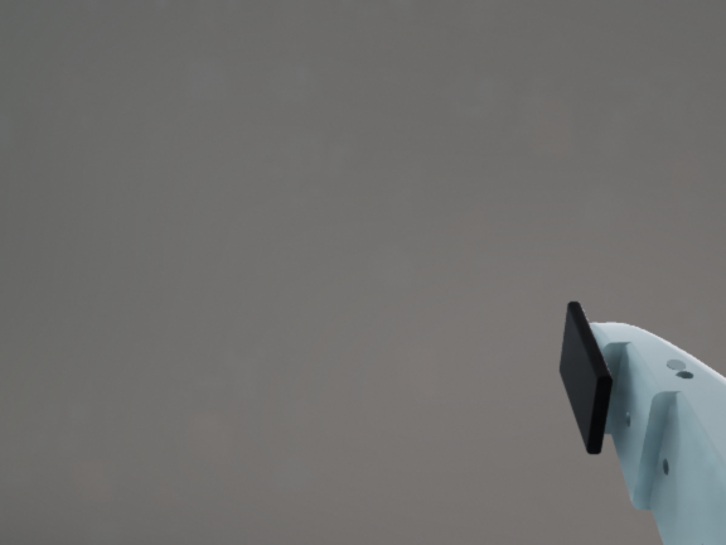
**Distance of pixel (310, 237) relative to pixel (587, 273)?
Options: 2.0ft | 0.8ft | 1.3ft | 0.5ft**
2.0ft

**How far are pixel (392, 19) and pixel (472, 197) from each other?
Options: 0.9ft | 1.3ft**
1.3ft

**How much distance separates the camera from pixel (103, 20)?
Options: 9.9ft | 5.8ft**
5.8ft

